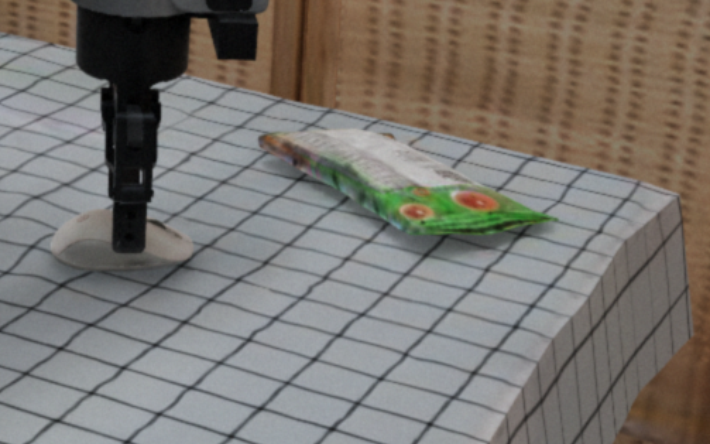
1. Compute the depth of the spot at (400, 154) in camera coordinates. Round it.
142 cm from the camera.
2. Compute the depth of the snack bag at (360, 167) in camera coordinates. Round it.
138 cm from the camera.
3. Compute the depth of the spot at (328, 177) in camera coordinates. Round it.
140 cm from the camera.
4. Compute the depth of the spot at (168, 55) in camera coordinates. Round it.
119 cm from the camera.
